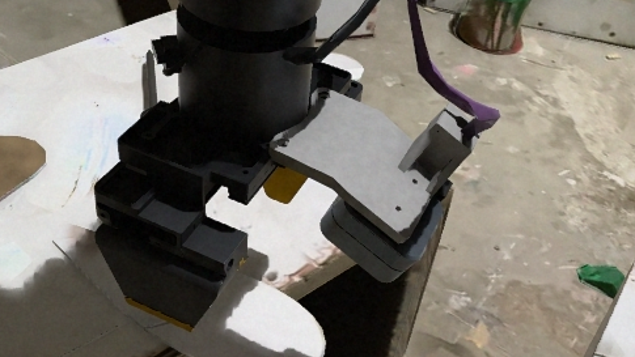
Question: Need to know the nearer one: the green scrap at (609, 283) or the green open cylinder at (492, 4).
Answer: green scrap

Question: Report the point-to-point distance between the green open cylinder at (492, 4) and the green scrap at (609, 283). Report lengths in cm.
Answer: 53.0

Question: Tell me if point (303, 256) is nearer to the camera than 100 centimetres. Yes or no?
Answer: yes

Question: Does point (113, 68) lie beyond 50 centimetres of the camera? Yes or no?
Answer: yes

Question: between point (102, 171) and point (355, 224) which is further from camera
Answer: point (102, 171)

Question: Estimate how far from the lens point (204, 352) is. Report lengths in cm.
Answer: 43.4

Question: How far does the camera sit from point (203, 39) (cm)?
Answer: 29.9

